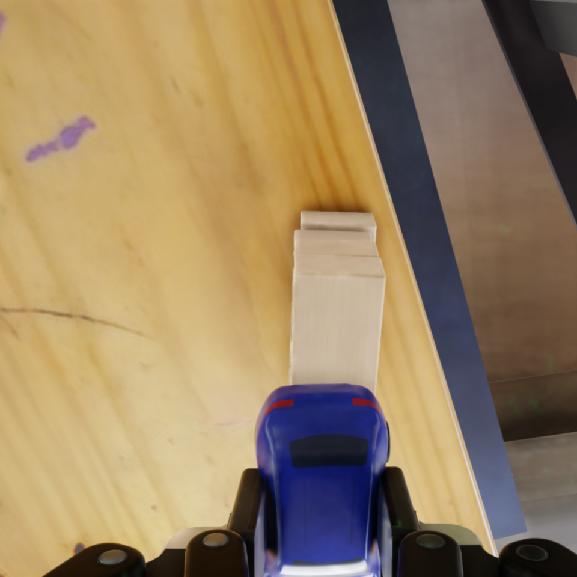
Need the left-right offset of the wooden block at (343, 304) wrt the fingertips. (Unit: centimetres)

right 0.6 centimetres

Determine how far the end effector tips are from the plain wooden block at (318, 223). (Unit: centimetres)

9.2 centimetres

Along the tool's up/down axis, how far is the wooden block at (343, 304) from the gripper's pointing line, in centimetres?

up 4.9 centimetres

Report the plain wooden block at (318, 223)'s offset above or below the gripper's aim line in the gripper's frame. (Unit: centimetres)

up 6.8 centimetres

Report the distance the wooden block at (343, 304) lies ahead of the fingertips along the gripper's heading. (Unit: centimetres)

2.0 centimetres

